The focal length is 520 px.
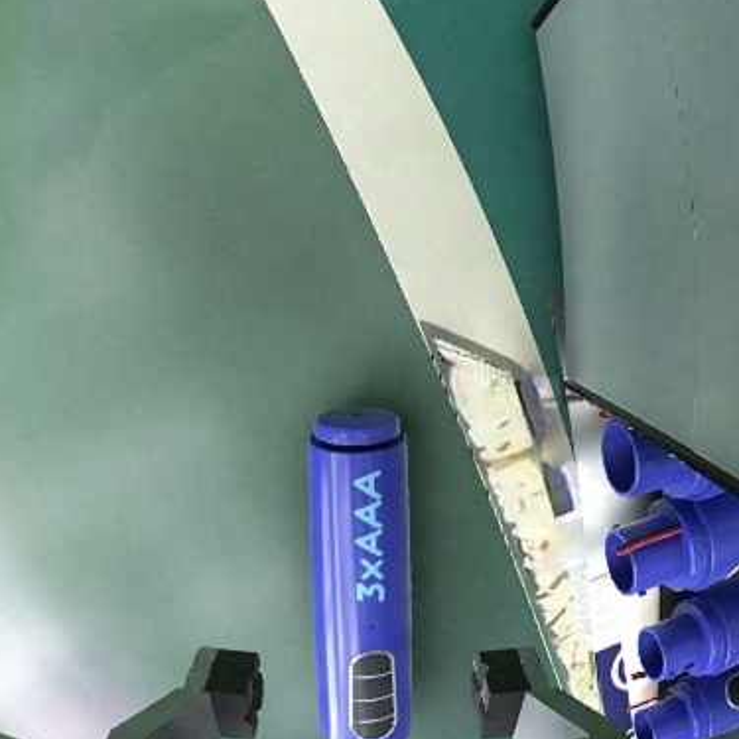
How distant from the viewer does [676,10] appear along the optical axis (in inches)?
2.74

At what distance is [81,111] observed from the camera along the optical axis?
158mm

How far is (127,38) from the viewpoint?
0.15 metres

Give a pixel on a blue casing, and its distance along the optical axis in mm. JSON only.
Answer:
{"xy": [371, 712], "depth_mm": 167}

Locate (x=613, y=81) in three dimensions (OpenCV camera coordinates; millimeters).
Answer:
(60, -70, 102)

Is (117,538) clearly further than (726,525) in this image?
Yes

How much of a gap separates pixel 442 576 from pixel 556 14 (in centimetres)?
20.8

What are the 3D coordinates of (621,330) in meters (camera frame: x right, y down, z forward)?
(0.065, -0.010, 0.122)

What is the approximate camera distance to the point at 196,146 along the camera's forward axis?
163mm

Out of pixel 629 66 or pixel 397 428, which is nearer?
pixel 629 66

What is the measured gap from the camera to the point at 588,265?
13.8 centimetres

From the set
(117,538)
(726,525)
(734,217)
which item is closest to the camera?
(734,217)

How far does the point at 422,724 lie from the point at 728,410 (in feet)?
0.74

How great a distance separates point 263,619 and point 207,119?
20.1cm

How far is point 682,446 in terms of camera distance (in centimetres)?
9.7

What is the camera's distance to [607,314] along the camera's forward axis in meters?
0.13

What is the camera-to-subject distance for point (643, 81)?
0.295 feet

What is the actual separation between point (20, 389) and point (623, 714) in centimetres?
32.9
